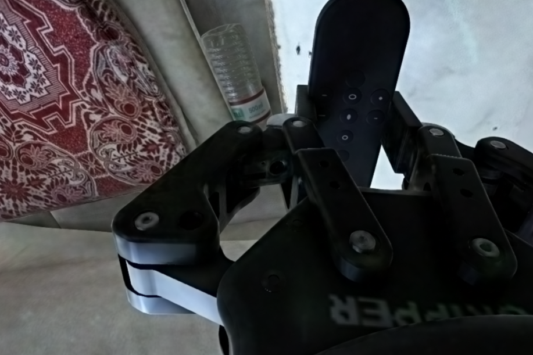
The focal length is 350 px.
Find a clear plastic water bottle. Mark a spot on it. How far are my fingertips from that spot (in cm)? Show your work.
Where the fingertips would meet: at (343, 106), depth ~ 16.8 cm
Clear plastic water bottle: at (249, 107), depth ~ 50.1 cm
Forward = object depth - fingertip depth = 50.1 - 16.8 = 33.3 cm
Right of the fingertips ~ -6.8 cm
Down from the fingertips ~ -2.1 cm
Distance = sqrt(forward**2 + right**2 + down**2) = sqrt(33.3**2 + (-6.8)**2 + (-2.1)**2) = 34.1 cm
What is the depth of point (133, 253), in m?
0.077
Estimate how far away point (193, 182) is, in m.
0.092
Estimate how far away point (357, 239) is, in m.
0.072
